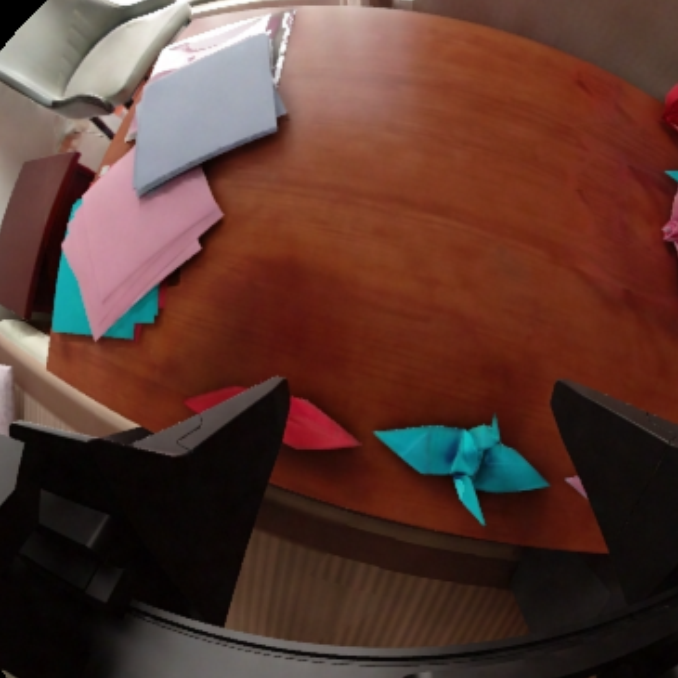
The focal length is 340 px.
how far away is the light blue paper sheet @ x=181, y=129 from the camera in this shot 26.8 centimetres
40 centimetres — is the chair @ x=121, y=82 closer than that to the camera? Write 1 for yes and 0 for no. 0
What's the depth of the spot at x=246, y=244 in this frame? 26.2 centimetres
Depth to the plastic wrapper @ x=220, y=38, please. 28.7 centimetres
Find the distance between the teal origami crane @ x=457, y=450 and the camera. 21.3 centimetres
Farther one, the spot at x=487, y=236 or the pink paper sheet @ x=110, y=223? the pink paper sheet @ x=110, y=223
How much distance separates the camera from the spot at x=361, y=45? 25.5 centimetres
